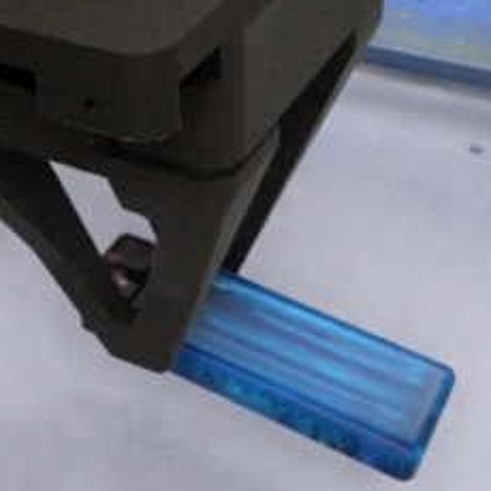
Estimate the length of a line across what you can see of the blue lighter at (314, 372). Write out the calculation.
Physical size ≈ 2.7 cm
Endpoints: (289, 428), (339, 320)
Size in pixels = √((339 − 289)² + (428 − 320)²) = 119 px
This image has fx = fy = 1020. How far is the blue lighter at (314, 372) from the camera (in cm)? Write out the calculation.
Depth = focal length × physical size / size in pixels = 1020 × 2.7 / 119 = 23.1 cm
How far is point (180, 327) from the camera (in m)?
0.202
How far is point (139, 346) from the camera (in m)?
0.215
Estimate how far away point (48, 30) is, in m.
0.131
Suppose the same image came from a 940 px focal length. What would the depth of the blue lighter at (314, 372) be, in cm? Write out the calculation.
Depth = focal length × physical size / size in pixels = 940 × 2.7 / 119 = 21.3 cm
